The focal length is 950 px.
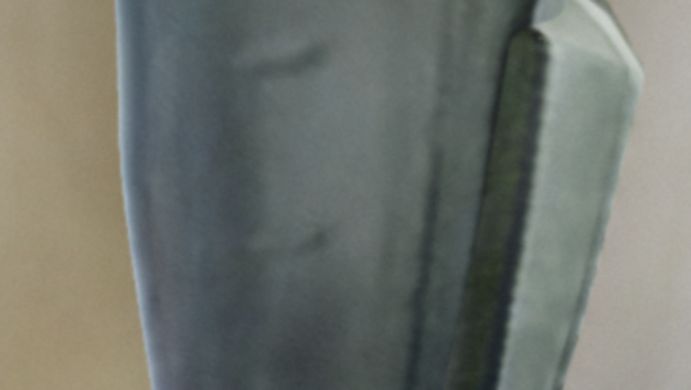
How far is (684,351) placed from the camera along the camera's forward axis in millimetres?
354

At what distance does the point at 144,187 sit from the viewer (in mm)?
104

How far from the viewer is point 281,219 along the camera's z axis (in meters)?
0.100

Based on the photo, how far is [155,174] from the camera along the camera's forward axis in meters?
0.101

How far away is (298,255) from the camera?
103mm

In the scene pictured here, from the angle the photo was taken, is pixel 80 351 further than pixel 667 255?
No

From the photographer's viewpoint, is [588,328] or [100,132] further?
[588,328]

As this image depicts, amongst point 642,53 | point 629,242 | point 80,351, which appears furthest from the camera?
point 629,242

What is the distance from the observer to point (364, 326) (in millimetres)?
109

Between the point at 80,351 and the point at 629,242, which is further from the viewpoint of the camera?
the point at 629,242

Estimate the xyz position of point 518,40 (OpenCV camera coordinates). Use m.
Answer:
(0.017, -0.015, 0.094)

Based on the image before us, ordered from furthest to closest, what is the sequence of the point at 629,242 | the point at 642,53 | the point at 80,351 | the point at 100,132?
1. the point at 629,242
2. the point at 642,53
3. the point at 80,351
4. the point at 100,132

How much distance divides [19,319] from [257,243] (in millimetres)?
126

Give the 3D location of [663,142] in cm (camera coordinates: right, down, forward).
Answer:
(10.2, -1.7, 31.4)

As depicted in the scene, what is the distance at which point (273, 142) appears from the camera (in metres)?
0.095

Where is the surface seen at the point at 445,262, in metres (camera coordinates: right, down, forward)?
(0.011, 0.008, 0.106)

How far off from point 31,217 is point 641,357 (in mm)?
245

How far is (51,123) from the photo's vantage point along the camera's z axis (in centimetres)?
18.3

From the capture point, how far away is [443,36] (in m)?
0.091

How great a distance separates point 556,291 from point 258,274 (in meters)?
0.035

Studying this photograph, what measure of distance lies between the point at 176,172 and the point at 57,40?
0.087 m
